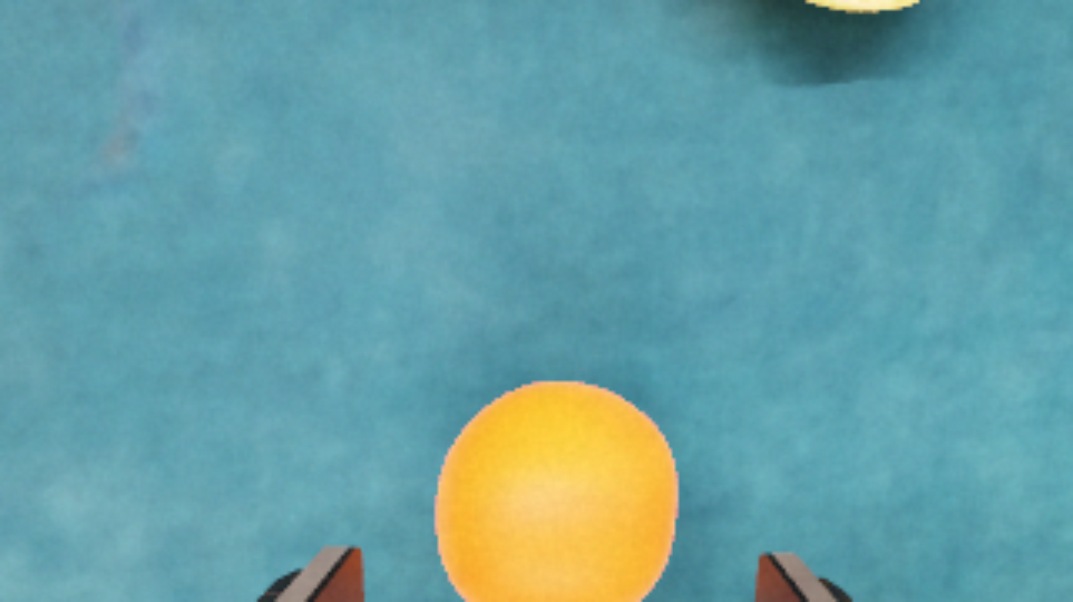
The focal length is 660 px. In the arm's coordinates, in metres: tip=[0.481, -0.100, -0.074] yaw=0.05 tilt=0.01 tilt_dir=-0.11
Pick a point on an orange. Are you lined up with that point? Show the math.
Orange: pixel (539, 506)
Going straight down, the gripper lands at: (560, 542)
Offset right in the image ≈ -0.006 m
Offset up in the image ≈ 0.008 m
Image right, in the arm's axes = (cos(yaw), sin(yaw)) = (cos(0.05), sin(0.05)) = (0.999, 0.050)
Image up, in the arm's axes = (-sin(yaw), cos(yaw)) = (-0.050, 0.999)
Move = offset right * image right + offset up * image up = -0.006 * (0.999, 0.050) + 0.008 * (-0.050, 0.999) = (-0.006, 0.008) m
Goal = tip + move = (0.481, -0.100) + (-0.006, 0.008) = (0.475, -0.092) m
Length of the move = sqrt((-0.006)^2 + 0.008^2) = 0.010 m
Lined up (within 0.02 m)? 0.010 < 0.02, so yes
